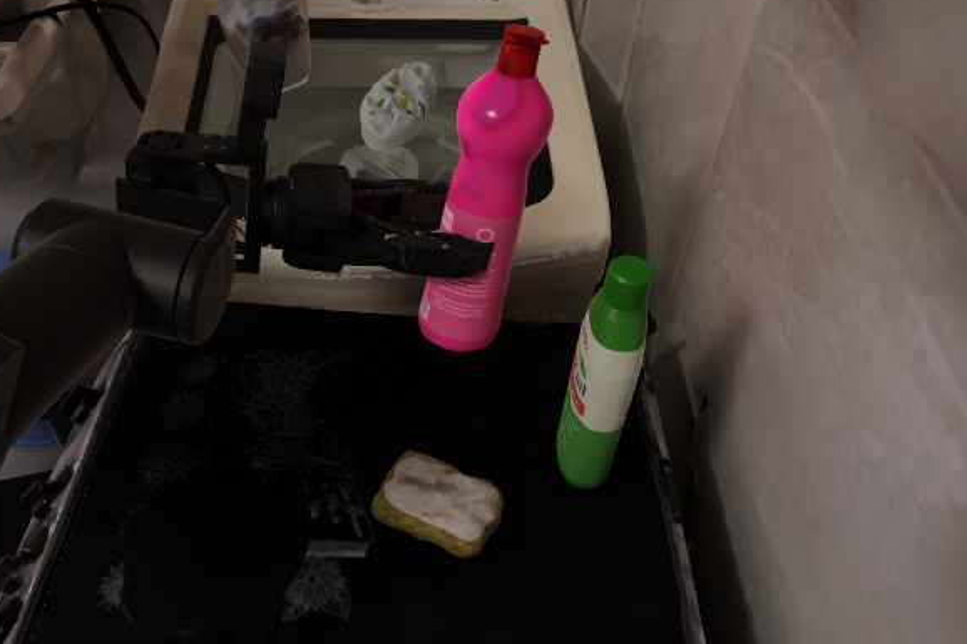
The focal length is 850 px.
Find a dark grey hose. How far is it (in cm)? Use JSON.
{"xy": [143, 101], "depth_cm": 134.5}
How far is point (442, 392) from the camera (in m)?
0.766
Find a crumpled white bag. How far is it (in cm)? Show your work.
Position in the image: (395, 119)
Opposite edges: (376, 83), (421, 128)
Size in the image = sqrt((421 - 376)**2 + (128 - 83)**2) = 64 px
True size ~ 7.8 cm
Distance = focal length * true size / size in the image = 850 * 7.8 / 64 = 103.6 cm
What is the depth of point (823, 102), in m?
0.618
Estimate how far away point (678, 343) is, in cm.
96.4
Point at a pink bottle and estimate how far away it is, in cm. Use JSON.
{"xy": [519, 111], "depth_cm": 58.7}
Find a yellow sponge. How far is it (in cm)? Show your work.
Position in the image: (442, 516)
Opposite edges: (385, 480), (496, 528)
Size in the image = sqrt((496 - 385)**2 + (528 - 480)**2) = 121 px
True size ~ 9.5 cm
Distance = focal length * true size / size in the image = 850 * 9.5 / 121 = 66.7 cm
